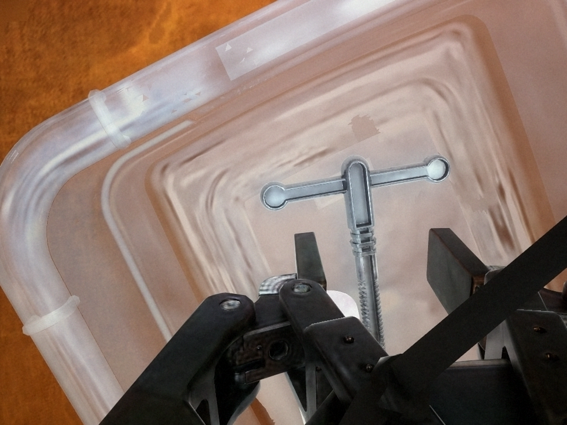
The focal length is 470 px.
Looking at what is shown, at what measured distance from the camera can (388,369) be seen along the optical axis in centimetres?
6.1

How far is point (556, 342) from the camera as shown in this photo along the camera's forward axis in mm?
92

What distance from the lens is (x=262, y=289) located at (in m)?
0.134

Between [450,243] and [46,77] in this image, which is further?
[46,77]

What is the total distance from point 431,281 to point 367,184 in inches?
4.60

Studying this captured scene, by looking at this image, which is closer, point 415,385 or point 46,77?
point 415,385

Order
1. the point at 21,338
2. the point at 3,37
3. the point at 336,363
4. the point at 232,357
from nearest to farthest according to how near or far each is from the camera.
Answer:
the point at 336,363, the point at 232,357, the point at 3,37, the point at 21,338

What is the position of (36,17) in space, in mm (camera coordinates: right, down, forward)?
(-136, -107, 257)

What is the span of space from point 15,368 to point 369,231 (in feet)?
0.757

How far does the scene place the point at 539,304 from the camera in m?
0.111

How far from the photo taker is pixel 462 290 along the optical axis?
138 millimetres

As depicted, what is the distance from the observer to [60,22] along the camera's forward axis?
258 mm

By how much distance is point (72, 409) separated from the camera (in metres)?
0.295

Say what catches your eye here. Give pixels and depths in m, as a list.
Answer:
- grey t-shaped handle (355, 190): 0.281 m

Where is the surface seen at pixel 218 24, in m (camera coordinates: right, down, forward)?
(-0.038, -0.109, 0.271)

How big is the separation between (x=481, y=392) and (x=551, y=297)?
49 mm

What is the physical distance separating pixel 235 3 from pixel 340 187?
124mm

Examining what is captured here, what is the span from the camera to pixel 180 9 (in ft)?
0.878
